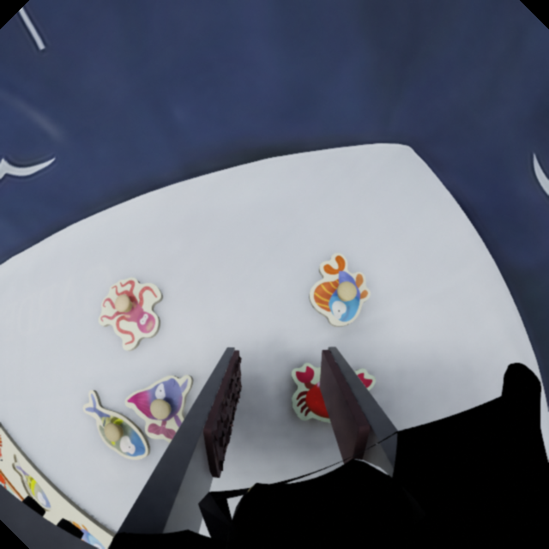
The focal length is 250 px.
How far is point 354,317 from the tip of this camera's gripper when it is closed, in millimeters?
78

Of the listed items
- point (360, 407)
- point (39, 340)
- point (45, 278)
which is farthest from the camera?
point (45, 278)

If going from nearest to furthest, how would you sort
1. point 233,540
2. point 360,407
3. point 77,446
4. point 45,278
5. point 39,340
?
point 233,540 < point 360,407 < point 77,446 < point 39,340 < point 45,278

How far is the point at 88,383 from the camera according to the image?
0.146 metres

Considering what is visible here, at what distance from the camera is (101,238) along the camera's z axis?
201 mm

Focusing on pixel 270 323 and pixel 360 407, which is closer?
pixel 360 407

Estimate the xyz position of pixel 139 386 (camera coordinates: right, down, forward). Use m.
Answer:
(-0.094, 0.078, 0.148)

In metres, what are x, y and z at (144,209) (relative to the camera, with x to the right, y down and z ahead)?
(-0.123, -0.061, 0.213)

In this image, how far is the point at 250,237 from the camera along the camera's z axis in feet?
0.643

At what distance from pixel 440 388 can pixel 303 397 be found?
101mm

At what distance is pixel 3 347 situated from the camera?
0.497 ft

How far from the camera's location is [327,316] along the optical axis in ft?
0.539

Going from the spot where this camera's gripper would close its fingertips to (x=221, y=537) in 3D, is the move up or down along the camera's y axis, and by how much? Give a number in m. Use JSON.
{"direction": "up", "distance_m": 0.025}

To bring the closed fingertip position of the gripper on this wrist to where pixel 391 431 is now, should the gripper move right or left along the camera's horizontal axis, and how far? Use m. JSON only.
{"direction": "right", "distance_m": 0.024}

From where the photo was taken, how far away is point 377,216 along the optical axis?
203 mm

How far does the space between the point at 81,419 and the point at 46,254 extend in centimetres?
17.9

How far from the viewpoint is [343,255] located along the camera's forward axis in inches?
7.39

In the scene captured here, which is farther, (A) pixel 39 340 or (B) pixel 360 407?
(A) pixel 39 340

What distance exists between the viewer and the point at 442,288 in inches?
6.84

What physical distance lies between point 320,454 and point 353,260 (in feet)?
0.456

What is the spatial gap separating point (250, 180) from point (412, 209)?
15.3 cm

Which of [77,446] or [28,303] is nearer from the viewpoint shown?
[77,446]

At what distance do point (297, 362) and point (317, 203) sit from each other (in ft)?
0.429

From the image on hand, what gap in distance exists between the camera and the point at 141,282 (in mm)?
181

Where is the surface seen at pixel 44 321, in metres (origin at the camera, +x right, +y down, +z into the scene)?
(-0.217, 0.044, 0.166)

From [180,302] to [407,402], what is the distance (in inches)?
6.88

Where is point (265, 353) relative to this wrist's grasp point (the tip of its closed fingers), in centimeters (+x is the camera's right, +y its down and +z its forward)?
(-0.9, 1.0, 5.3)
